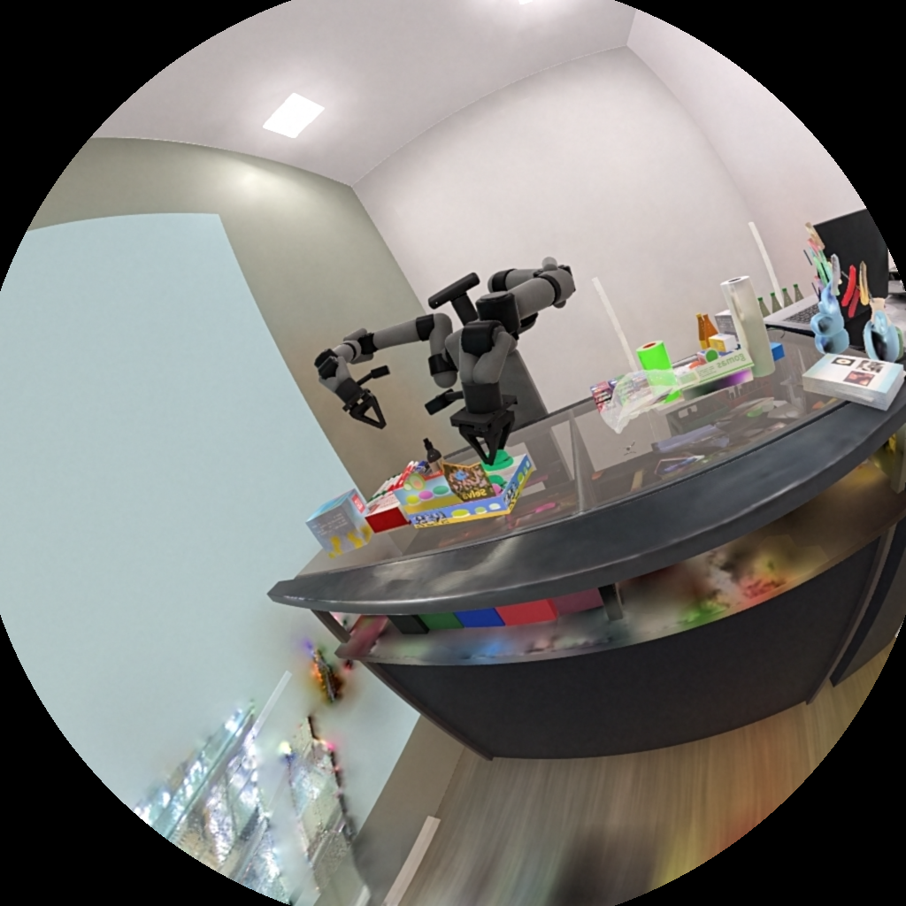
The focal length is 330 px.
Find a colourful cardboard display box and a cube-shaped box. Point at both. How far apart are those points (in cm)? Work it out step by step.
Colourful cardboard display box: at (418, 490), depth ≈ 52.5 cm
Cube-shaped box: at (348, 513), depth ≈ 60.8 cm
Offset across the image ≈ 15.8 cm
Depth offset = 60.8 - 52.5 = 8.3 cm
Distance = √(offset across the image² + depth offset²) = √(15.8² + 8.3²) = 17.8 cm
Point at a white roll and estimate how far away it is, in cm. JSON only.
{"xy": [755, 328], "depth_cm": 34.0}
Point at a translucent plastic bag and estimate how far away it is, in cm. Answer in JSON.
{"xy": [628, 407], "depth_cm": 43.3}
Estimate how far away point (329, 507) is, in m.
0.630
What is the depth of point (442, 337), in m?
1.023
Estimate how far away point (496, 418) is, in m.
0.474
